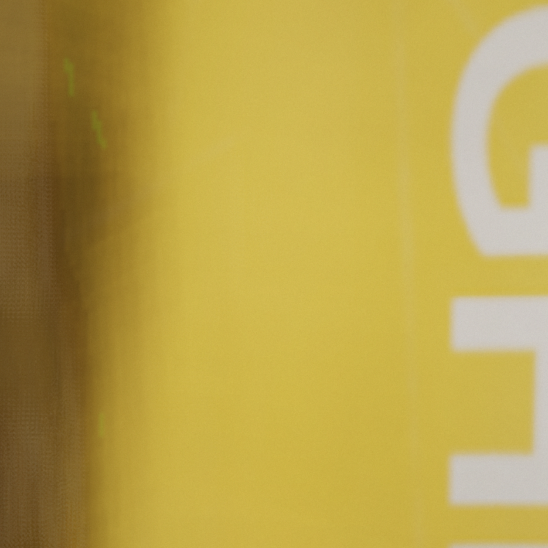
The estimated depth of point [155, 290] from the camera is 2 inches.
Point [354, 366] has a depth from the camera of 2 inches.
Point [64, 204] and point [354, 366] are 1 inch apart.
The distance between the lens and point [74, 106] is 2 inches.
